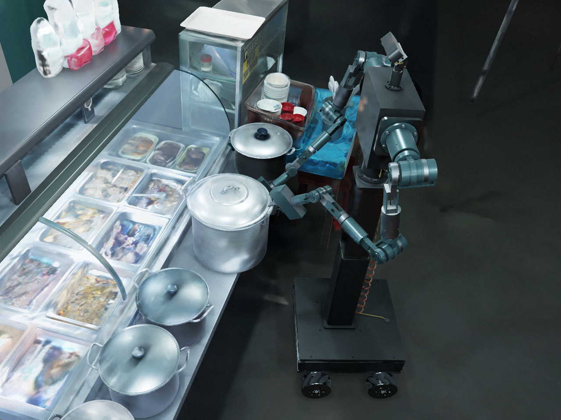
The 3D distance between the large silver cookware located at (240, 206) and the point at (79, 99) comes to 0.80m.
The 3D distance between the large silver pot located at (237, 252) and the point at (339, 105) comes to 0.84m.
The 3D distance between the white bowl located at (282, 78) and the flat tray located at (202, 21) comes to 0.60m.
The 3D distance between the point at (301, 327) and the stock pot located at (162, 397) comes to 1.11m.
